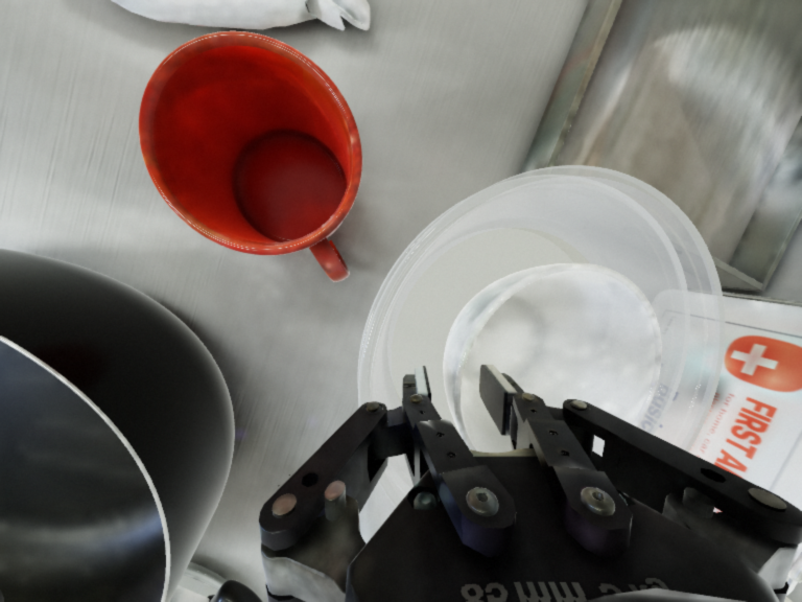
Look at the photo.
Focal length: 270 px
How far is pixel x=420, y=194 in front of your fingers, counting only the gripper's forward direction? 7.5 cm
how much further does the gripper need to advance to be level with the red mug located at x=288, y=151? 5.4 cm
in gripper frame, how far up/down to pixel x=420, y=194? 11.9 cm up
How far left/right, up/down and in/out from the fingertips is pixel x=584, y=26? 10.8 cm to the right; 24.3 cm up; 8.9 cm forward
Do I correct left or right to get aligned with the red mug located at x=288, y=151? left
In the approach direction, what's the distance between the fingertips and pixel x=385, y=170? 7.0 cm
